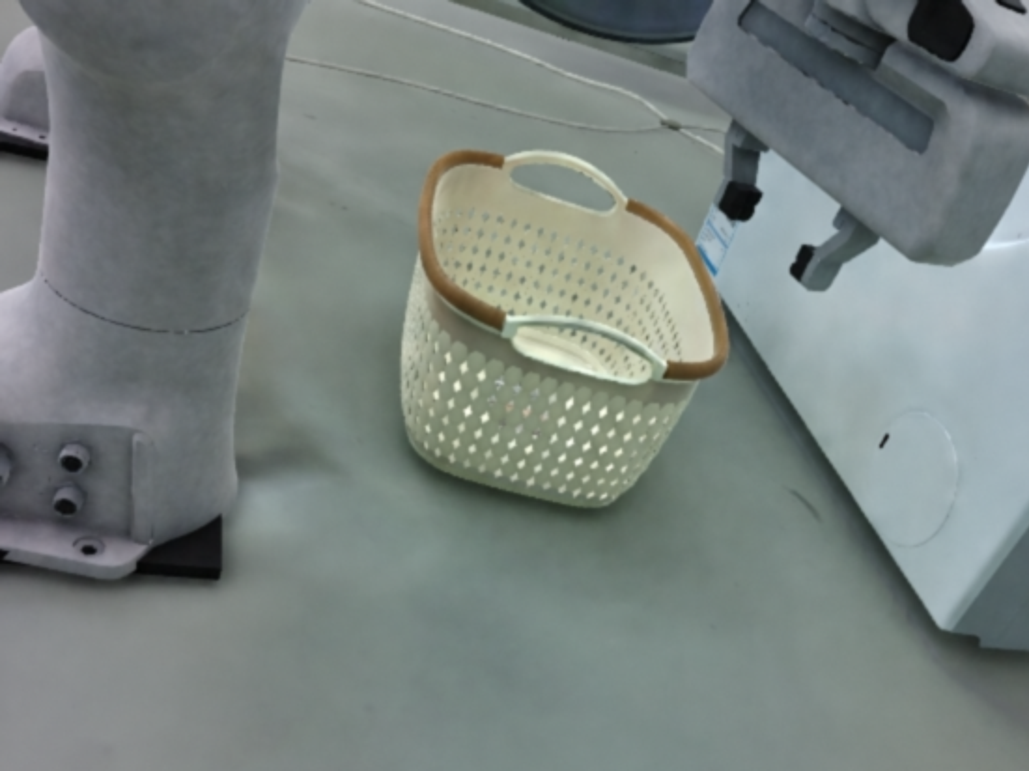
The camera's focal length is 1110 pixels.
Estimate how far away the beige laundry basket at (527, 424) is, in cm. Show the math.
Physical size ≈ 23.2 cm
Edge pixels: (407, 308), (728, 349)
Size in pixels = √((728 - 407)² + (349 - 308)²) = 324 px
Distance from the camera = focal length · physical size / size in pixels = 1110 · 23.2 / 324 = 79.5 cm
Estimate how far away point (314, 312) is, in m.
0.927
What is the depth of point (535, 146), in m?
1.460
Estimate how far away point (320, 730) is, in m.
0.591
